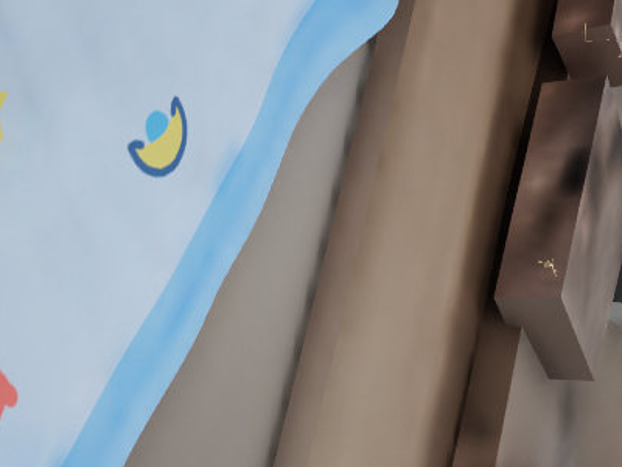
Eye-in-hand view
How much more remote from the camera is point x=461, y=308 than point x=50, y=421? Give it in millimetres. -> 152 mm
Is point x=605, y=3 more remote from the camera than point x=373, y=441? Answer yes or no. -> yes
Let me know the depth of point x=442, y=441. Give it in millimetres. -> 362 mm
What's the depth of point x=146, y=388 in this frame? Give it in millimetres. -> 247 mm
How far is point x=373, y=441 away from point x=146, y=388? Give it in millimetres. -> 98 mm
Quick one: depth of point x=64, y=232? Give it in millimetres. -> 225 mm
